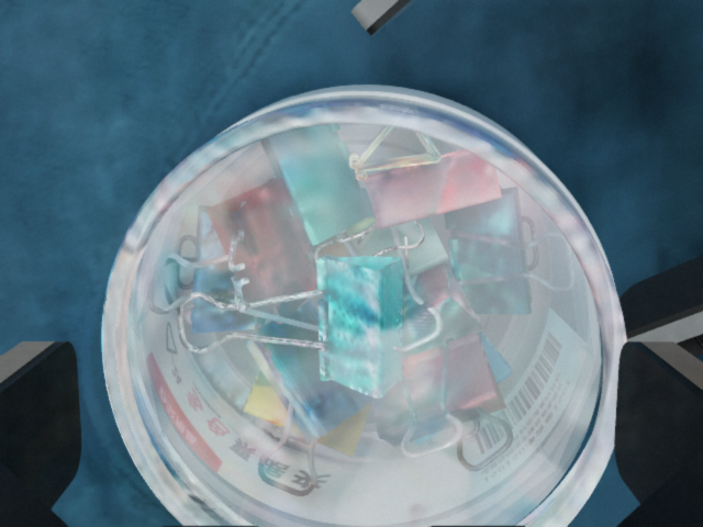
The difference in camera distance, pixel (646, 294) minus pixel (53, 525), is 0.14 metres.
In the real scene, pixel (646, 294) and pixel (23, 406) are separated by 0.14 metres, point to point.
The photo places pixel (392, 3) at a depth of 0.17 metres.
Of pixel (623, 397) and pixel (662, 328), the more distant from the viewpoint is pixel (662, 328).
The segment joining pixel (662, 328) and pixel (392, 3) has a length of 0.09 metres.
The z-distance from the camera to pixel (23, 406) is 0.11 metres.
